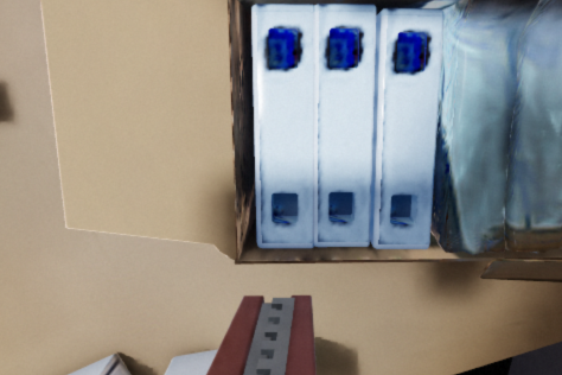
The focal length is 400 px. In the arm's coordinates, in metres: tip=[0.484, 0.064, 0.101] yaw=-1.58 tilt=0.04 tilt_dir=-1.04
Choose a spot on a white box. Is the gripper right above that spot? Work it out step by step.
White box: at (292, 228)
Where the gripper would land: (293, 213)
Error right in the image: about 0.000 m
Error up in the image: about -0.003 m
Image right, in the arm's axes = (cos(yaw), sin(yaw)) = (cos(-1.58), sin(-1.58)) = (-0.009, -1.000)
Image up, in the arm's axes = (-sin(yaw), cos(yaw)) = (1.000, -0.009)
Move = error right * image right + error up * image up = 0.000 * (-0.009, -1.000) + (-0.003) * (1.000, -0.009) = (-0.003, 0.000) m
Target = tip + move = (0.484, 0.064) + (-0.003, 0.000) = (0.481, 0.064) m
Distance to move = sqrt((-0.003)^2 + 0.000^2) = 0.003 m
Lined up (within 0.02 m)? 0.003 < 0.02, so yes
